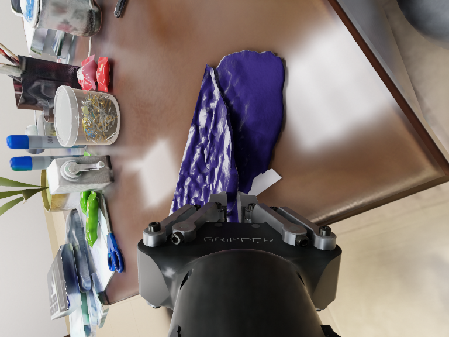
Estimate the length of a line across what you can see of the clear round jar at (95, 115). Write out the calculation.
Real size ≈ 8.8 cm
Opposite edges: (95, 91), (97, 144)
Apparent size = √((97 - 95)² + (144 - 91)²) = 53 px
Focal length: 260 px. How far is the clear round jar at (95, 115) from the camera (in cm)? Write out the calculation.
Depth = focal length × real size / apparent size = 260 × 8.8 / 53 = 43.2 cm
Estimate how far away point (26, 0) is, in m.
0.402
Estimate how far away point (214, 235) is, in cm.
12.8
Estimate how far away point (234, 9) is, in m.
0.262
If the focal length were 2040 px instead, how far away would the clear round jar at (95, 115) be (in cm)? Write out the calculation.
Depth = focal length × real size / apparent size = 2040 × 8.8 / 53 = 338.7 cm
